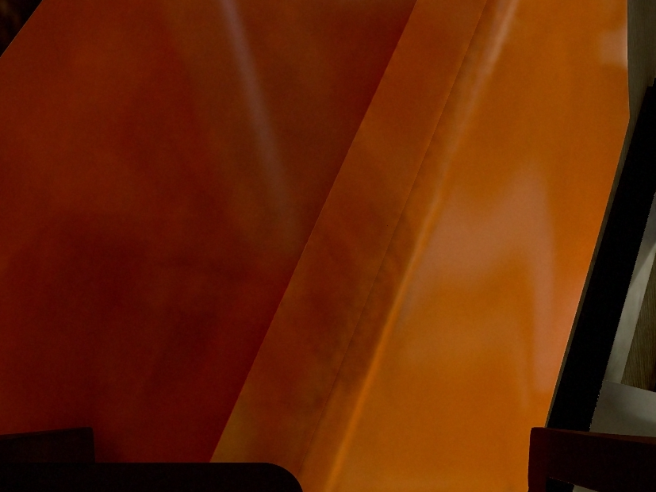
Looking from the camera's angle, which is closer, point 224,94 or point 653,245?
point 224,94

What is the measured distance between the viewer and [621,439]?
0.155 metres

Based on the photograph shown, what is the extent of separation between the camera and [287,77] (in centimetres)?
26.5

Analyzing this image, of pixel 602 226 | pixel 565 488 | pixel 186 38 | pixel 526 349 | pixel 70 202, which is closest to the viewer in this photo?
pixel 565 488

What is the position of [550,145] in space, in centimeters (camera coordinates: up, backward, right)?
(4.2, -37.6, 9.2)

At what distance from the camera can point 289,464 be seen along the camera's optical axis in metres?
0.195

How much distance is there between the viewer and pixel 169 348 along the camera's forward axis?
8.63 inches

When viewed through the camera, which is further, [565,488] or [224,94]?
[224,94]

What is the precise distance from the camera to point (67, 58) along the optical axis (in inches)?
11.97

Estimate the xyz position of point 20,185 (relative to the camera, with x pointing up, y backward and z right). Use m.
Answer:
(0.018, -0.272, -0.093)

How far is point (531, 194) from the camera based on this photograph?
0.359 metres

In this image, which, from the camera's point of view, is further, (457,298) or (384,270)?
(457,298)

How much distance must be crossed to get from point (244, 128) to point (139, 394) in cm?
8.4

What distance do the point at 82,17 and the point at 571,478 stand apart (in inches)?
9.08

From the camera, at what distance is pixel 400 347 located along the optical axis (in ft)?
0.807

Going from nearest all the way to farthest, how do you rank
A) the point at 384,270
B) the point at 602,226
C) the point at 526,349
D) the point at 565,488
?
the point at 565,488 < the point at 384,270 < the point at 526,349 < the point at 602,226

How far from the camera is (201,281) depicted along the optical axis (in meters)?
0.229

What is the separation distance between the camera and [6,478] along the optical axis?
12.4 cm

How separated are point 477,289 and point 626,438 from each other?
155 millimetres

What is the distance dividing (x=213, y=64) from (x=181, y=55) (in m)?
0.015

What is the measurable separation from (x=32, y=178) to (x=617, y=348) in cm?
133.8

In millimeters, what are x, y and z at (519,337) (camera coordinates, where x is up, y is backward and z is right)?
(-38, -372, 79)

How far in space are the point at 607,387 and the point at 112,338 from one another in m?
1.281
